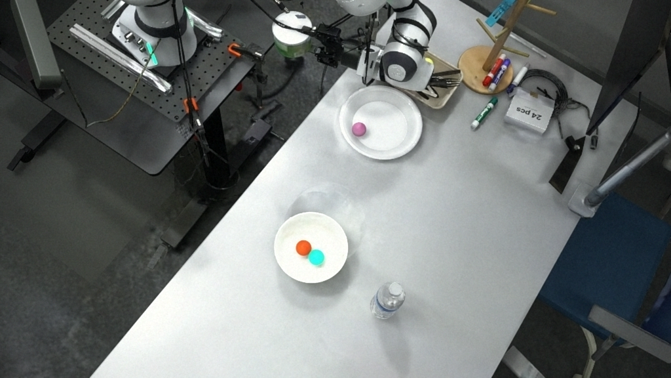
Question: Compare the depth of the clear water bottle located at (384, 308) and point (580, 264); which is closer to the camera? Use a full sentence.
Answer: For the clear water bottle located at (384, 308) versus point (580, 264), closer to the camera is the clear water bottle located at (384, 308).

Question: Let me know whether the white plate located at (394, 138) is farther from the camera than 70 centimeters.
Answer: yes

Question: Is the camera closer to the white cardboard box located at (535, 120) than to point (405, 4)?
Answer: no

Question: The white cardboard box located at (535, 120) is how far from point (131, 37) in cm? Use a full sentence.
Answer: The vector from point (131, 37) to the white cardboard box located at (535, 120) has a length of 111 centimeters.

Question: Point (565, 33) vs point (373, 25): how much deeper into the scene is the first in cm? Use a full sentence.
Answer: Relative to the camera, point (565, 33) is deeper than point (373, 25) by 99 centimeters.

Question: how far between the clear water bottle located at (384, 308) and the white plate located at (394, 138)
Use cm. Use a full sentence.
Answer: A straight line from the clear water bottle located at (384, 308) to the white plate located at (394, 138) would be 51 centimeters long.

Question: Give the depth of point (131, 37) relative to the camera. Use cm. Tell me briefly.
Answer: The depth of point (131, 37) is 159 centimeters.

